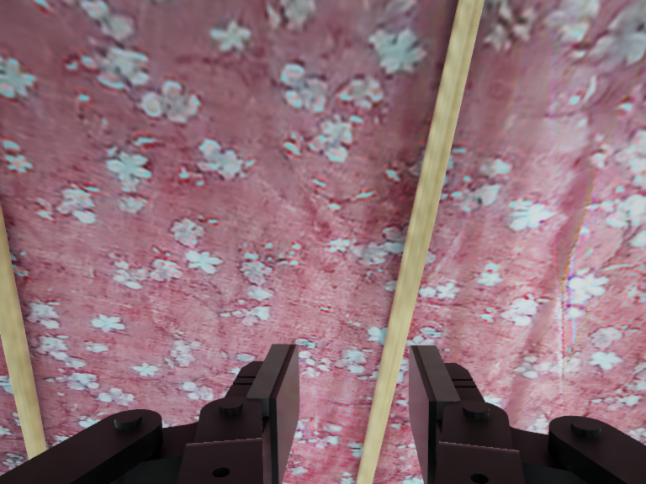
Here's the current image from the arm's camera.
The camera is separated from the wooden chopstick near x=437, y=151 by 144 millimetres.
Along the camera's viewing axis, the spot at pixel x=97, y=449 is 96 millimetres out.
The distance separating the wooden chopstick near x=437, y=151 and the spot at pixel x=97, y=449 is roughly 103 millimetres.
The distance from the camera to the spot at pixel x=458, y=436 is 99 millimetres.
When the spot at pixel x=25, y=403 and the spot at pixel x=410, y=371 are compared by camera distance, the farther is the spot at pixel x=25, y=403.
The range from the camera to the spot at pixel x=2, y=231 is 168 millimetres.
